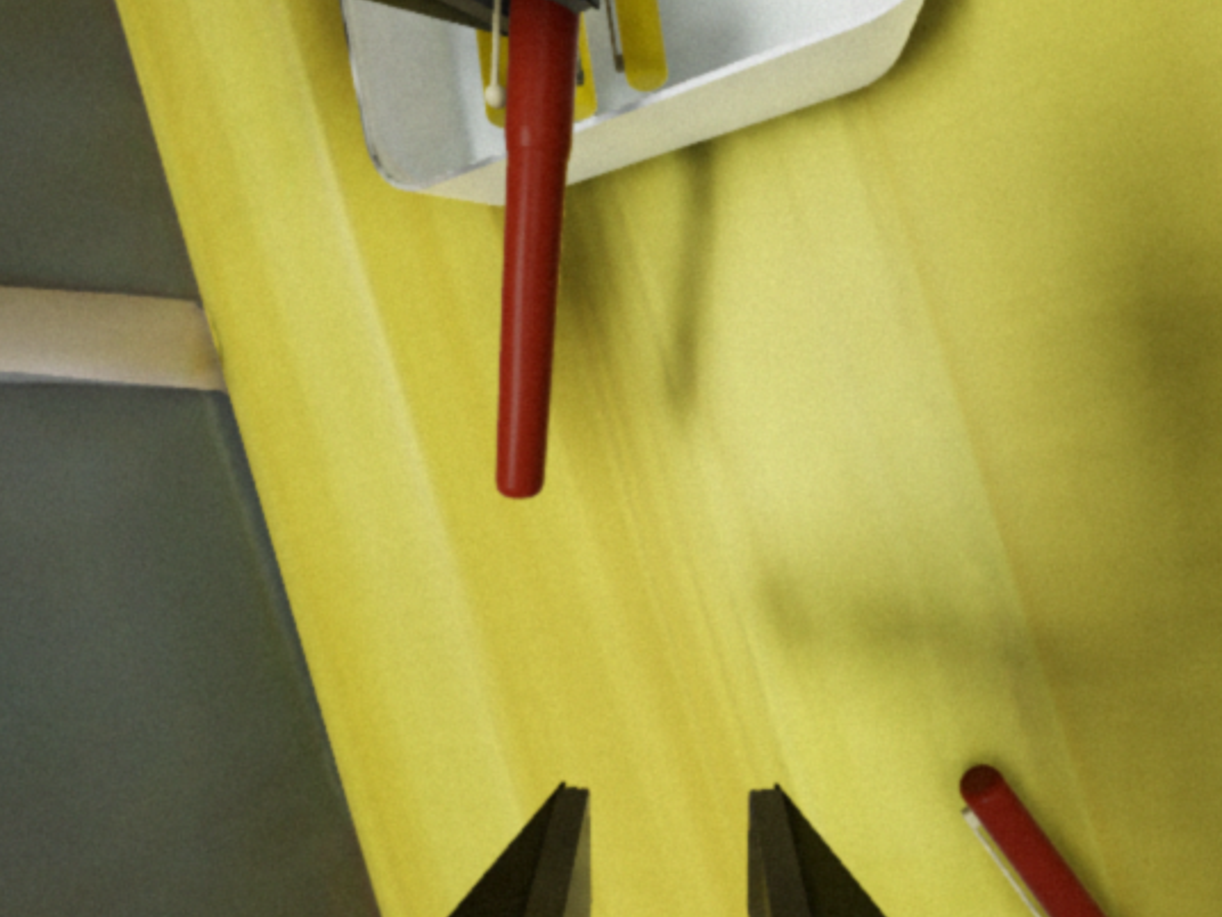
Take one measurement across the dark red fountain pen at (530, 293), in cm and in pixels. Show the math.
Real span ≈ 7.7 cm
Endpoints: (522, 499), (537, 150)
Apparent span = √((537 - 522)² + (499 - 150)²) = 349 px
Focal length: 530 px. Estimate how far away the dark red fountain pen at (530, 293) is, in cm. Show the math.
Depth = focal length × real span / apparent span = 530 × 7.7 / 349 = 11.7 cm
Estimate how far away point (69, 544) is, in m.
0.248
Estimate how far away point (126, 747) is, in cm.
24.6
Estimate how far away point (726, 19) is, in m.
0.176
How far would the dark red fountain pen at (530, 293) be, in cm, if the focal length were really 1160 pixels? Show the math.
Depth = focal length × real span / apparent span = 1160 × 7.7 / 349 = 25.6 cm
